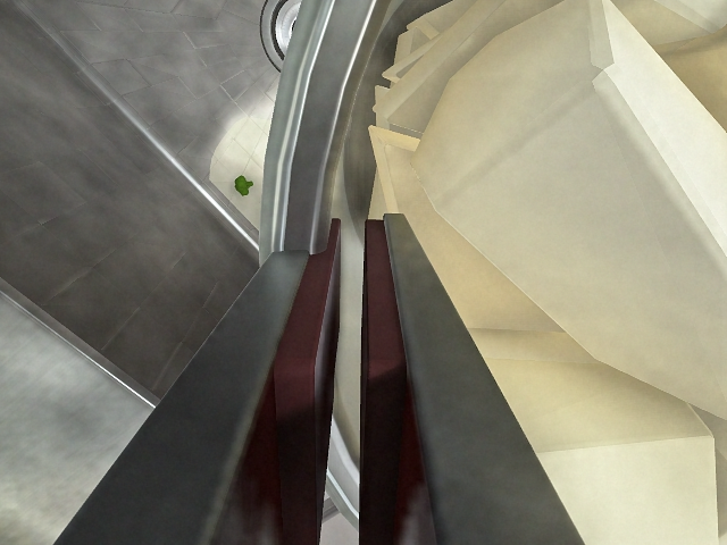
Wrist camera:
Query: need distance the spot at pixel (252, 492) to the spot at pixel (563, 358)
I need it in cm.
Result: Approx. 7.4 cm
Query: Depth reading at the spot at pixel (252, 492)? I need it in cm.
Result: Approx. 2.6 cm
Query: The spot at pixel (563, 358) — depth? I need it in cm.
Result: Approx. 8.4 cm
